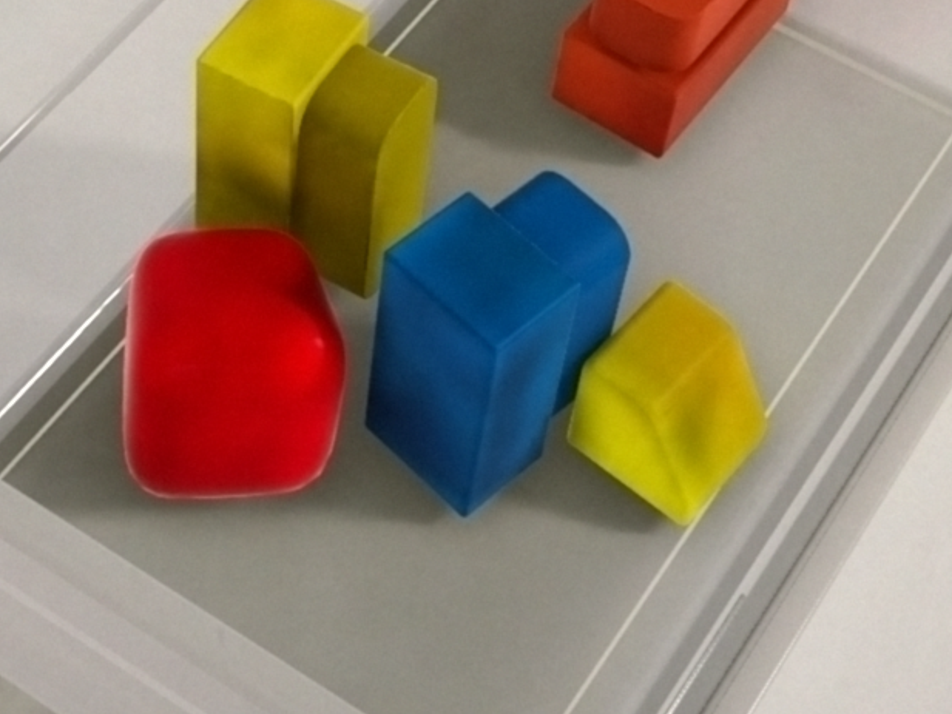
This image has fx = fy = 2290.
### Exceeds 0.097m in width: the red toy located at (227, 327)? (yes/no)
No.

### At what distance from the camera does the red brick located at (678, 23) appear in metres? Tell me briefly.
From the lens, the red brick located at (678, 23) is about 0.517m away.

